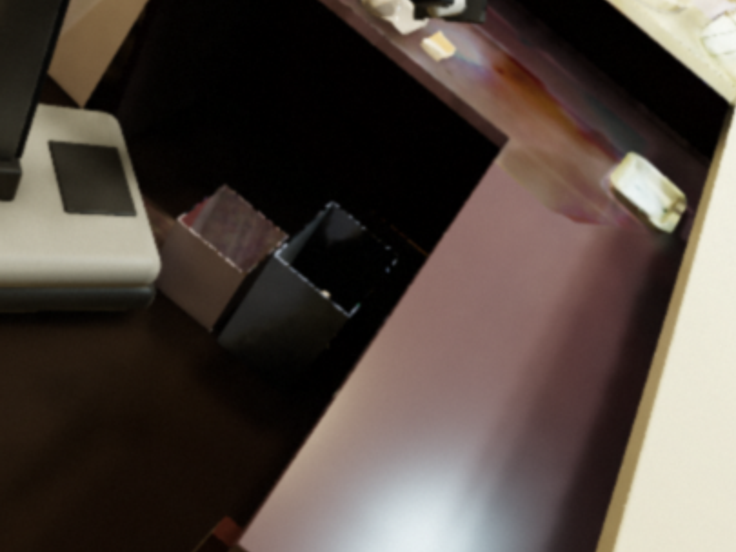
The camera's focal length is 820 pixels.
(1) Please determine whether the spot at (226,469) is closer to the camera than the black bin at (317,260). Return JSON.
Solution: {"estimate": true}
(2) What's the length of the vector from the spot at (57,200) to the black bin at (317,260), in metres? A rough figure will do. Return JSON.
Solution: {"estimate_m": 0.6}
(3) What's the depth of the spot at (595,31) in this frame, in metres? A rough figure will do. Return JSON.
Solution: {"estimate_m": 2.0}
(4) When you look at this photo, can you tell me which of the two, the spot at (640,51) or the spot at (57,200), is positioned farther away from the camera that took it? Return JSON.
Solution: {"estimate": "spot at (640,51)"}
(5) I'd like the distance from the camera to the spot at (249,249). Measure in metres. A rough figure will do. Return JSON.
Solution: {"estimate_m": 2.0}
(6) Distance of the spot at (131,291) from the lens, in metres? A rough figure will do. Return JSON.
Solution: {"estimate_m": 1.8}
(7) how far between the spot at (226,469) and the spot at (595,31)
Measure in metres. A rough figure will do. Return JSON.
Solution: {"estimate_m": 1.3}
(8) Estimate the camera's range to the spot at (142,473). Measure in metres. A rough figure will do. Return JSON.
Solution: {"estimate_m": 1.6}
